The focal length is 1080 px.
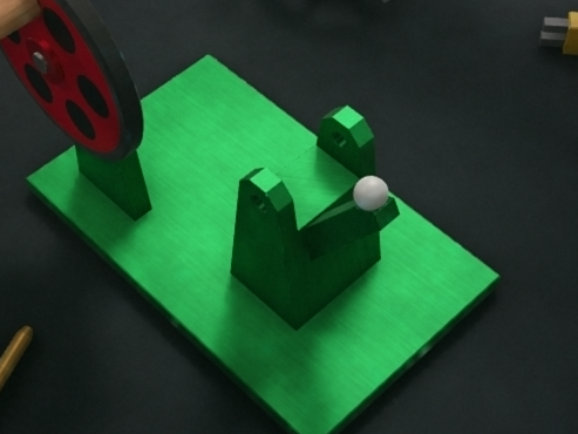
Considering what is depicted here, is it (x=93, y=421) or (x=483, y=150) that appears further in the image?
(x=483, y=150)

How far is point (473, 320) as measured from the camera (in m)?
0.540

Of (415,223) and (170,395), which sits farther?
(415,223)

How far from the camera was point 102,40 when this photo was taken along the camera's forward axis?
1.416 ft

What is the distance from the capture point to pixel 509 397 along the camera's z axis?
1.688ft

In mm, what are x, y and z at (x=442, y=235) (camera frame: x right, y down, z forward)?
(79, 9, 556)

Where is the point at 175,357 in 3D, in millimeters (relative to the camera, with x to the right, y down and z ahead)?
(-56, 69, 528)

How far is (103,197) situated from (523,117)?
24.2 centimetres

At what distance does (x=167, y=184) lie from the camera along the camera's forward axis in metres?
0.576

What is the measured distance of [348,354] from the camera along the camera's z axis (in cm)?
51.4

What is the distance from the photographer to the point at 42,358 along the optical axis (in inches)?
20.77

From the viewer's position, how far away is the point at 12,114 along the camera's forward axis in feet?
2.044

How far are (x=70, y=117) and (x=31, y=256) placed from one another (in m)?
0.098

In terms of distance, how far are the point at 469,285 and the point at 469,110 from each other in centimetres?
12.9

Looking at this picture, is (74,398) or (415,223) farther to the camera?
(415,223)

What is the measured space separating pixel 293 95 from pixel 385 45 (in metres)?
0.069

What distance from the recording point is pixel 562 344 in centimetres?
53.2
